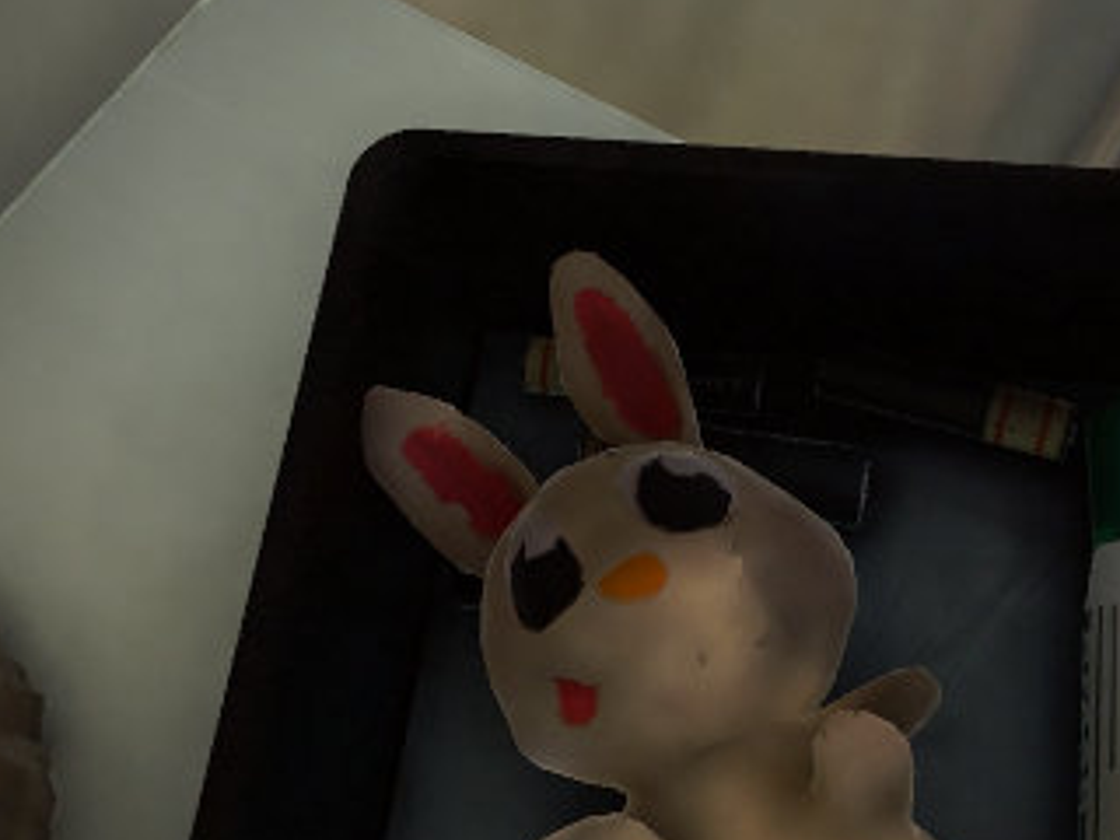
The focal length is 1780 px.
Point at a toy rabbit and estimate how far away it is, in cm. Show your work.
Location: (708, 635)
Edges: (541, 766), (850, 558)
Apparent size = sqrt((850 - 541)**2 + (766 - 558)**2) = 372 px
True size ~ 5.6 cm
Distance from the camera = focal length * true size / apparent size = 1780 * 5.6 / 372 = 26.8 cm
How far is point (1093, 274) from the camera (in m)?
0.291
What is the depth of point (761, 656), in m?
0.256
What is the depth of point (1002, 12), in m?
1.020
